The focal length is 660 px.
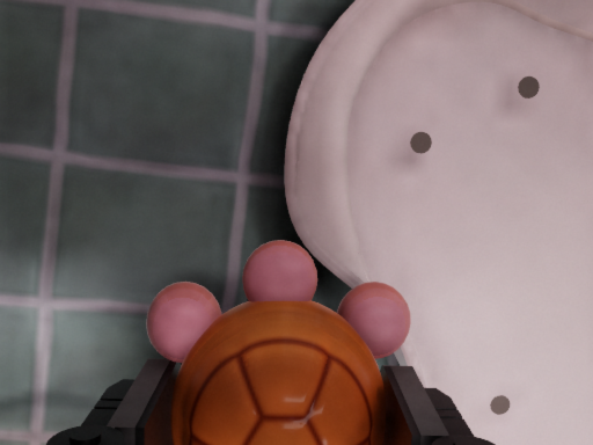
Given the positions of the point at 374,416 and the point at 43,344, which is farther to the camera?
the point at 43,344

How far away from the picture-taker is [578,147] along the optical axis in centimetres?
17.5

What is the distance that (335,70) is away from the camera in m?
0.159

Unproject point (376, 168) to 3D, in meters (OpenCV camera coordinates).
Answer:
(0.021, -0.014, 0.172)

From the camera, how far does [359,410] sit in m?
0.130

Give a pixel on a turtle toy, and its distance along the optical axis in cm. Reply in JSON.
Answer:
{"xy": [239, 355], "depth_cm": 13.0}

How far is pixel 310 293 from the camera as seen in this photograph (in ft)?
0.461

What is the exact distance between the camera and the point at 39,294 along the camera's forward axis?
173 millimetres

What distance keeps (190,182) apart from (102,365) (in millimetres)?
56

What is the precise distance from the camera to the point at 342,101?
165 mm

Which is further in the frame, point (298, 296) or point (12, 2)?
point (12, 2)

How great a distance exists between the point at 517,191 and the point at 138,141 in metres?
0.101

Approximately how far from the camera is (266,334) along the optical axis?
0.131m

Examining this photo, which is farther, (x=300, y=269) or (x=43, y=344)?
(x=43, y=344)

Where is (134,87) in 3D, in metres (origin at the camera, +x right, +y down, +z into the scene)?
(-0.041, -0.034, 0.167)

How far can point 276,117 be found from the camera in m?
0.171

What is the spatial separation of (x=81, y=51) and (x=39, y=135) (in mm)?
24

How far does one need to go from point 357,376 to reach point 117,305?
75mm
